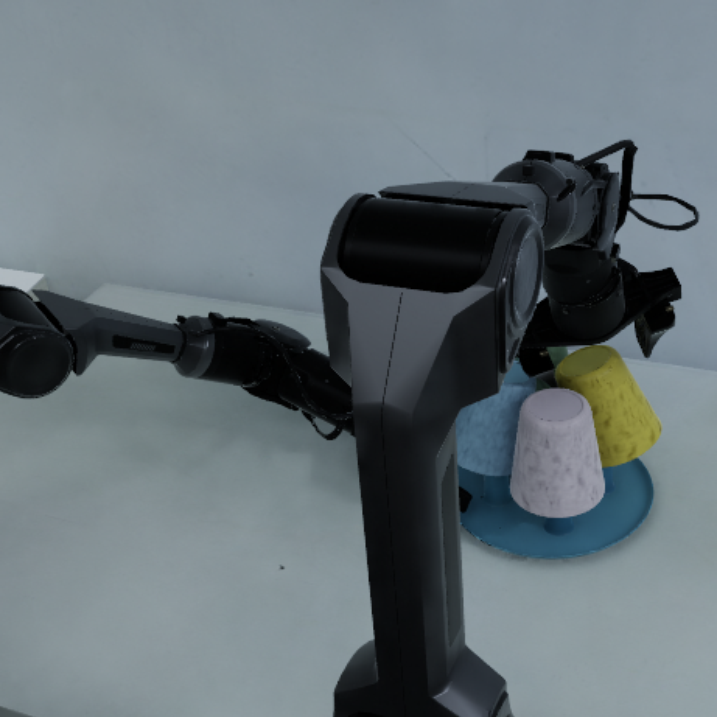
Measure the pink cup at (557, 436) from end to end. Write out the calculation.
Real span ≈ 10.6 cm
Edge pixels: (557, 388), (557, 517)
Span in pixels = 517 - 388 = 129 px
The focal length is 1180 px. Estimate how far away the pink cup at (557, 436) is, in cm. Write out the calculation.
Depth = focal length · real span / span in pixels = 1180 · 10.6 / 129 = 97.0 cm
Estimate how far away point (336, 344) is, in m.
0.580
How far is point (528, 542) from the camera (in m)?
1.014
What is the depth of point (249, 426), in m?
1.198
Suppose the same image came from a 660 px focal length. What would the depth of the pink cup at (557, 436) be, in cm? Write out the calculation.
Depth = focal length · real span / span in pixels = 660 · 10.6 / 129 = 54.2 cm
